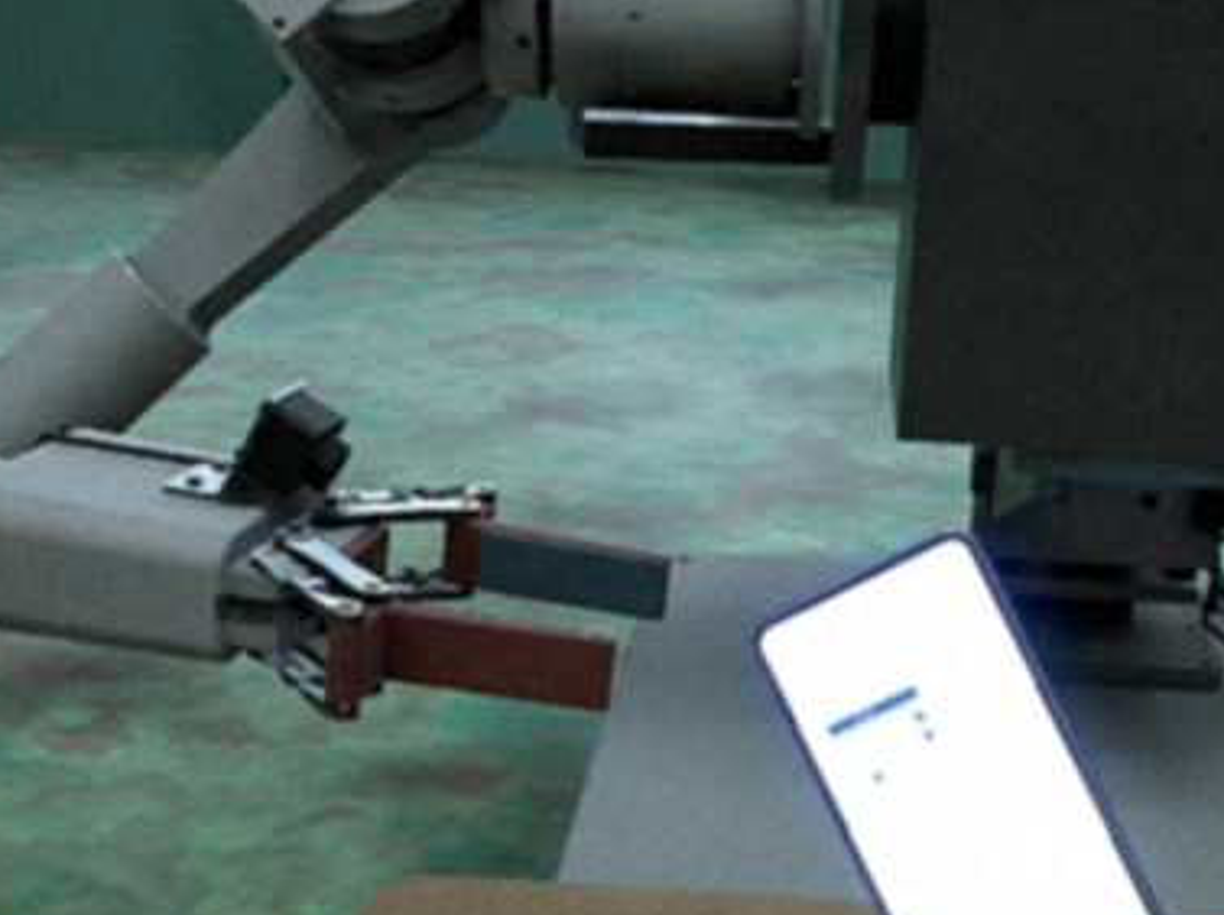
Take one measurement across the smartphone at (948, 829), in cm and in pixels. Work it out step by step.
Actual size ≈ 7.8 cm
Edge pixels: (860, 872), (1087, 762)
Apparent size = √((1087 - 860)² + (872 - 762)²) = 252 px
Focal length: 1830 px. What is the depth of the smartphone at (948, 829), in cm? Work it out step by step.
Distance = focal length × actual size / apparent size = 1830 × 7.8 / 252 = 56.6 cm
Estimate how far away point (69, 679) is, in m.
2.011
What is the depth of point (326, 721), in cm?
194.3
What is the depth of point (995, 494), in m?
1.066
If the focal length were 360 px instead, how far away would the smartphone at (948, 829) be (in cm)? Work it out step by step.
Distance = focal length × actual size / apparent size = 360 × 7.8 / 252 = 11.1 cm
